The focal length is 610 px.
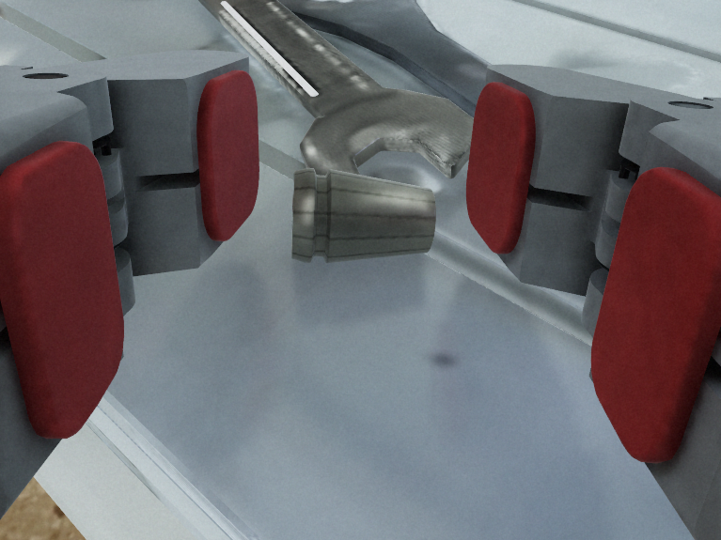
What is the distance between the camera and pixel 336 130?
0.183m

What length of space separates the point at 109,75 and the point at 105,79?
0.012 metres

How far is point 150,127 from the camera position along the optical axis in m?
0.100

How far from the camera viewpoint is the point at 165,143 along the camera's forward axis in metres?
0.102

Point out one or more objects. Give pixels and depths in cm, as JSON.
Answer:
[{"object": "open-end wrench", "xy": [445, 132], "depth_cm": 17.8}, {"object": "small collet", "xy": [348, 206], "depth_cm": 13.8}]

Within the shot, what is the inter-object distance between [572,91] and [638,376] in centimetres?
5.7

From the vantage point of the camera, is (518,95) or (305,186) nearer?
(518,95)

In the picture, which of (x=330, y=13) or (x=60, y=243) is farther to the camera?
(x=330, y=13)

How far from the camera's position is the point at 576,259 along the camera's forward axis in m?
0.107

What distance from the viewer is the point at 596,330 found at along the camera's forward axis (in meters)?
0.080

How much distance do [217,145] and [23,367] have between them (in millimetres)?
60

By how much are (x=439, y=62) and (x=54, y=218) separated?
191mm

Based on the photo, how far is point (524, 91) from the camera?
4.34 inches

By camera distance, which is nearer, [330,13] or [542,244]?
[542,244]

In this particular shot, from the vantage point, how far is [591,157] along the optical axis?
0.328ft

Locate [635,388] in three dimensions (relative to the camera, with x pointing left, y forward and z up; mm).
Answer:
(-31, 68, -13)

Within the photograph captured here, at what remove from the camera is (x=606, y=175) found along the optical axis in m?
0.099

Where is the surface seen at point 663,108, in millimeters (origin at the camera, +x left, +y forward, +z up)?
(-41, 83, 22)
